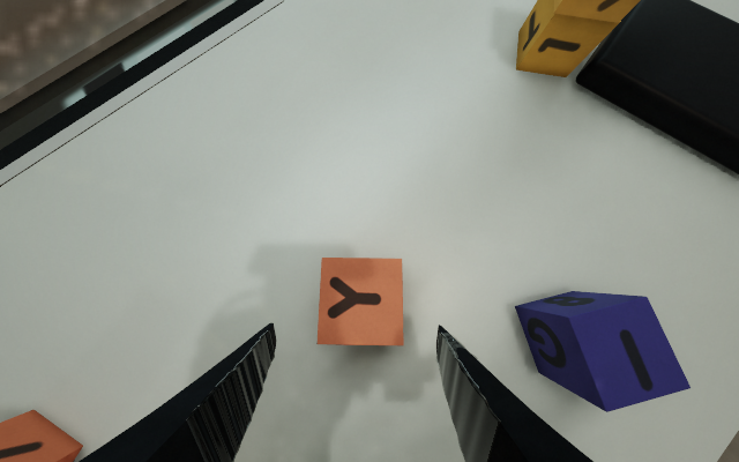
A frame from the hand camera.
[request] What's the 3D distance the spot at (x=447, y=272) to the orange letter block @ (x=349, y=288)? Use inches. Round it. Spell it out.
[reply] Four inches
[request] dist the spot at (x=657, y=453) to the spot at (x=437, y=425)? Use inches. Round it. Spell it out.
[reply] Six inches
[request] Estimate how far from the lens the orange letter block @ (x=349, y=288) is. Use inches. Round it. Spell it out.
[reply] Five inches
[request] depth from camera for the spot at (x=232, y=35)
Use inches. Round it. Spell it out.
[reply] Nine inches
